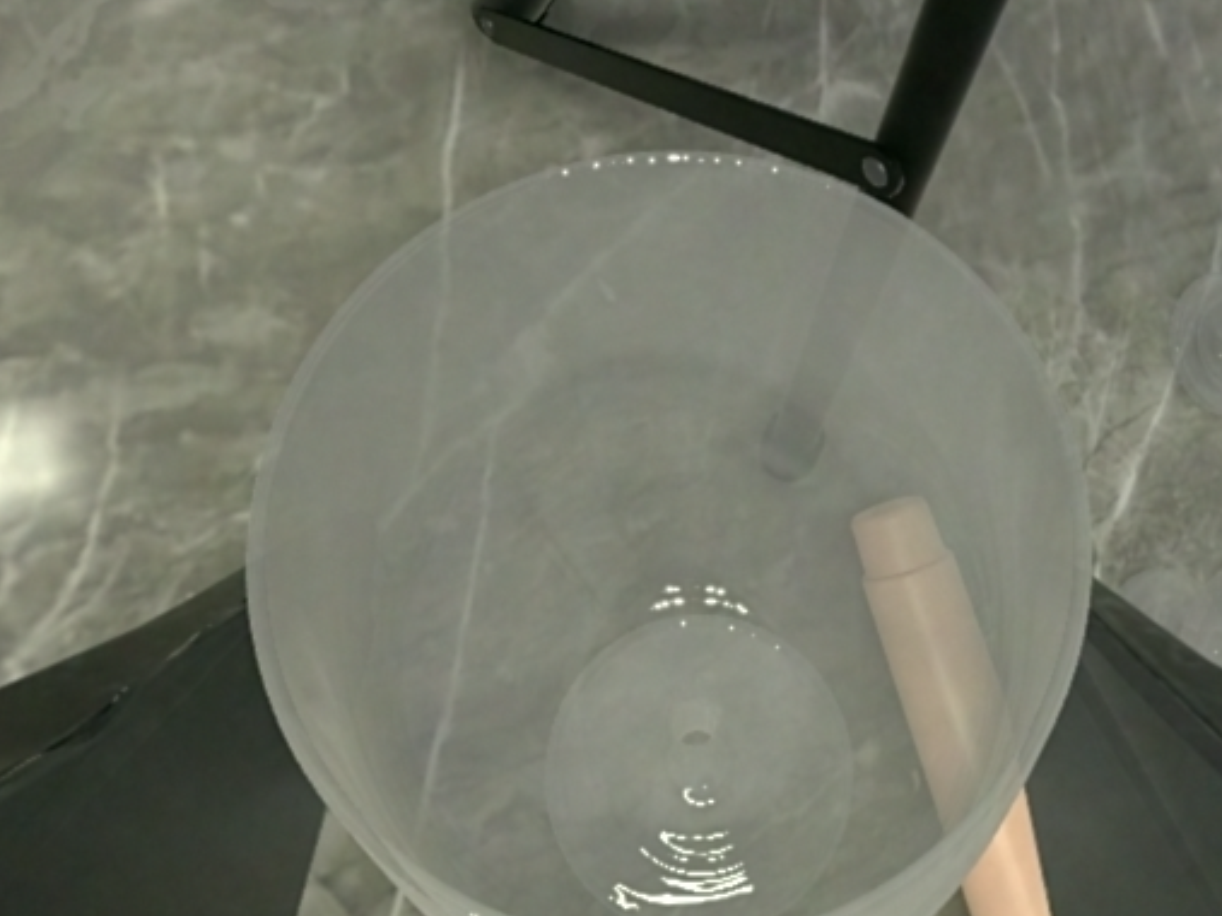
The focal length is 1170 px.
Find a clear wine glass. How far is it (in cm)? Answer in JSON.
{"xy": [517, 519], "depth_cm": 16.4}
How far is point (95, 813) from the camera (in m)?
0.09
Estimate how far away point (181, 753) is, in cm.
9.8
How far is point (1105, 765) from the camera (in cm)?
10.6
